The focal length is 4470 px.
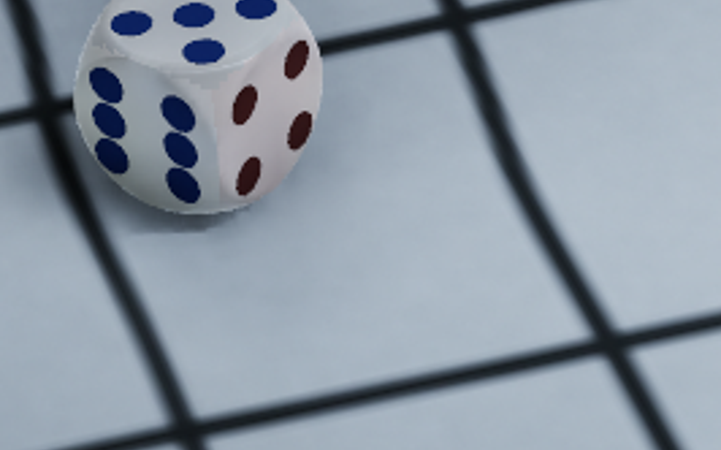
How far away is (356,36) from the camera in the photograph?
0.408m

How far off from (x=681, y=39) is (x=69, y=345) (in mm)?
68

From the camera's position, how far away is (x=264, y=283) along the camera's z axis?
1.249 ft

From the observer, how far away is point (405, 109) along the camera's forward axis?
0.400m

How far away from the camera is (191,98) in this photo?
379mm

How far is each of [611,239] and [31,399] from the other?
0.172ft

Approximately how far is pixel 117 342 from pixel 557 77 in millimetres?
52

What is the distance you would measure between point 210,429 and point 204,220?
2.8 centimetres

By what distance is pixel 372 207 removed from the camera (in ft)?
1.275

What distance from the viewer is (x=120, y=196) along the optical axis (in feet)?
1.282

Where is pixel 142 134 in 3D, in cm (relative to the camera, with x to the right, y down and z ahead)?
(-1.9, -0.8, 38.5)

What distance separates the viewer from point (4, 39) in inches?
16.11

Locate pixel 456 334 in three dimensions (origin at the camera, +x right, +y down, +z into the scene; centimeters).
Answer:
(0.8, 0.9, 37.5)

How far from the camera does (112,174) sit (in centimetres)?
39.1

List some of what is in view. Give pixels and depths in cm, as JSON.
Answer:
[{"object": "white die", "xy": [199, 44], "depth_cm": 38.2}]
